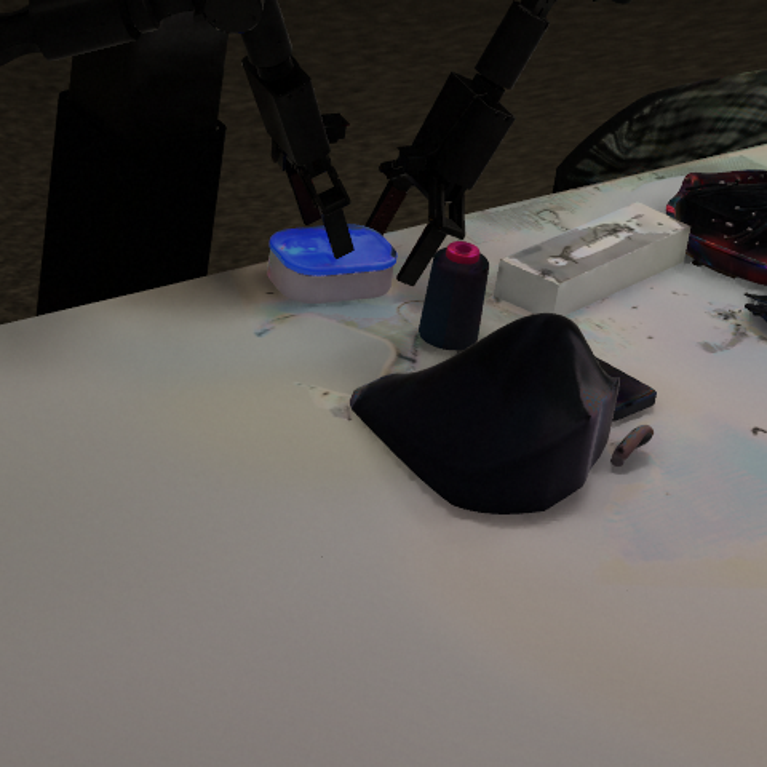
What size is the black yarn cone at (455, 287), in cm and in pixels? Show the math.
True size ≈ 11.7 cm
Edge pixels: (445, 349), (463, 241)
Size in pixels = √((463 − 445)² + (349 − 241)²) = 109 px
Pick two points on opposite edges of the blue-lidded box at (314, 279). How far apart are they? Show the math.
True size ≈ 13.3 cm
Edge pixels: (266, 273), (387, 290)
Size in pixels = √((387 − 266)² + (290 − 273)²) = 122 px
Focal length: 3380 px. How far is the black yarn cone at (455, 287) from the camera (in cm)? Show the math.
Depth = focal length × true size ÷ size in pixels = 3380 × 11.7 ÷ 109 = 362.8 cm
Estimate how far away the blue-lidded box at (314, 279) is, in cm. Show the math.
Depth = focal length × true size ÷ size in pixels = 3380 × 13.3 ÷ 122 = 368.5 cm
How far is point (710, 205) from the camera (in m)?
3.930
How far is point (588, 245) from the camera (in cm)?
376.0
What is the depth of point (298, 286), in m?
3.624
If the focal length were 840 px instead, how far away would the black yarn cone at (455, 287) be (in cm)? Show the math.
Depth = focal length × true size ÷ size in pixels = 840 × 11.7 ÷ 109 = 90.2 cm
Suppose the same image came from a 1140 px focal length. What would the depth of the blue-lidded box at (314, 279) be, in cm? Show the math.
Depth = focal length × true size ÷ size in pixels = 1140 × 13.3 ÷ 122 = 124.3 cm
